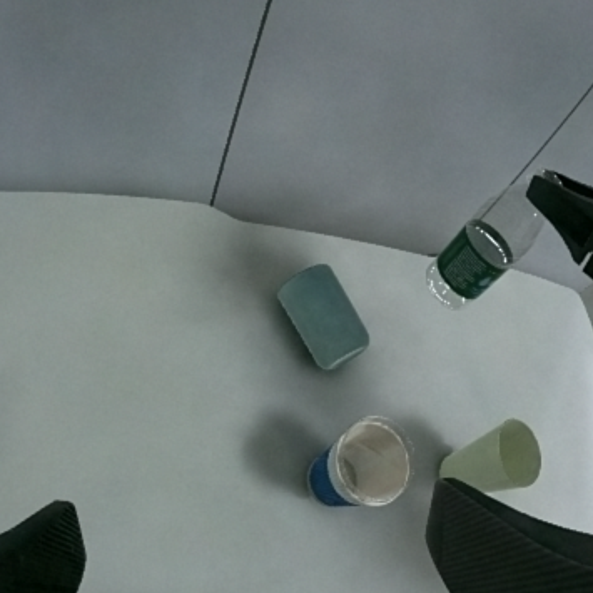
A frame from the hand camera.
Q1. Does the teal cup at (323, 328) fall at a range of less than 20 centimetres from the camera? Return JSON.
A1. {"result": false}

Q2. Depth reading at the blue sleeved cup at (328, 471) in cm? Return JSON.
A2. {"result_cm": 36.8}

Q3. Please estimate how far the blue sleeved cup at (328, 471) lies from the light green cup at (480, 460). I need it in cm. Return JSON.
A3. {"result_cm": 17.6}

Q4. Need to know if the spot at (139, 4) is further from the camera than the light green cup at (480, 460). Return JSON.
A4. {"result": false}

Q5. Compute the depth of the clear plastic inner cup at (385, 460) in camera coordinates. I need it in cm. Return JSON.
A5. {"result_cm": 39.9}

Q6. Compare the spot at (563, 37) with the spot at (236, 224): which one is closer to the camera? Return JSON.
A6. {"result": "spot at (563, 37)"}

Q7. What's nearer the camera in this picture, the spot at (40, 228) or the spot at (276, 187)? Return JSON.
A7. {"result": "spot at (40, 228)"}

